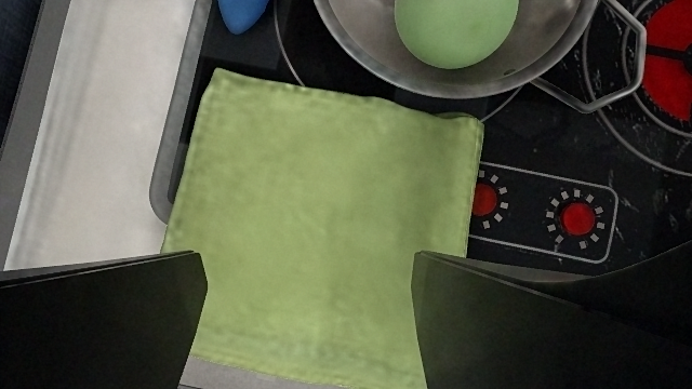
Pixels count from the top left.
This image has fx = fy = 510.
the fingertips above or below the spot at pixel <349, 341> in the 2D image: Above.
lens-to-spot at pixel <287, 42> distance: 19.9 centimeters.
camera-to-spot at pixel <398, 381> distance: 18.1 centimeters.
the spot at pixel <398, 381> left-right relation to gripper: Right.
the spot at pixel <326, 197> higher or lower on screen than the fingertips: Higher.
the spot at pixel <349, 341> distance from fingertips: 7.8 centimeters.
